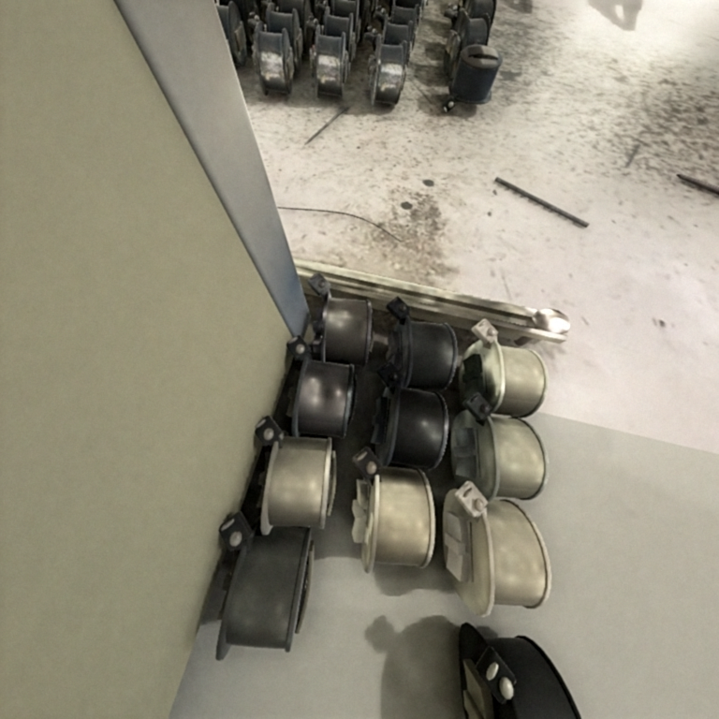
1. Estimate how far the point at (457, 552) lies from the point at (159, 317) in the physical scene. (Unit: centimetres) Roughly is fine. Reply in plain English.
Estimated: 11 cm.
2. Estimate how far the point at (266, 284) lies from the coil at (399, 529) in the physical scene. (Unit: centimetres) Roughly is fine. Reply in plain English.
Estimated: 8 cm.
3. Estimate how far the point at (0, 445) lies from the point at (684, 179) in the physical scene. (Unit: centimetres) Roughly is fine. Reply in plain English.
Estimated: 35 cm.
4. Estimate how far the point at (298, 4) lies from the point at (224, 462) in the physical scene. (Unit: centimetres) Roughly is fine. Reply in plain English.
Estimated: 33 cm.
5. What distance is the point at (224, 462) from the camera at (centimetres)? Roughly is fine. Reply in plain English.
It's 7 cm away.
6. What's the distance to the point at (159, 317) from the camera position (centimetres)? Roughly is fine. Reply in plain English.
Looks like 4 cm.
